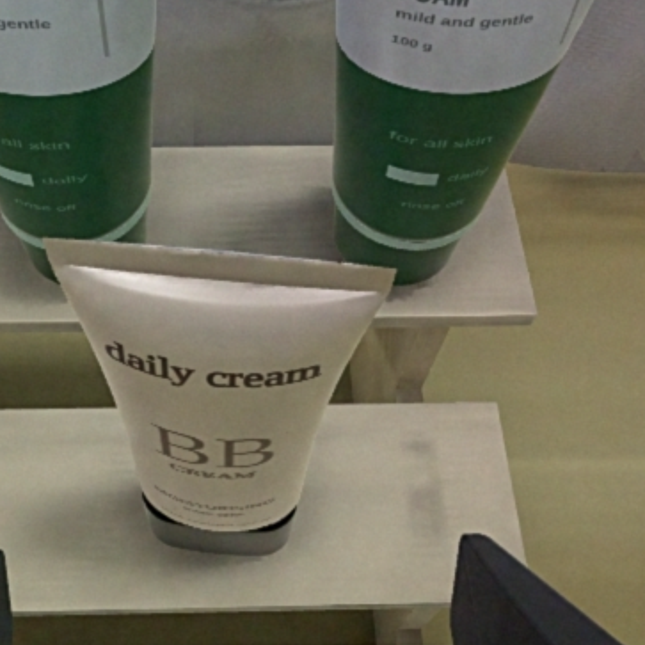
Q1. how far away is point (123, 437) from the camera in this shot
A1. approx. 22.7 cm

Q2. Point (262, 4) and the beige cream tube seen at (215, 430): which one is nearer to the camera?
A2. the beige cream tube seen at (215, 430)

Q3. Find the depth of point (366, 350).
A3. approx. 29.1 cm

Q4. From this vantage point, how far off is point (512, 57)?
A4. approx. 14.6 cm

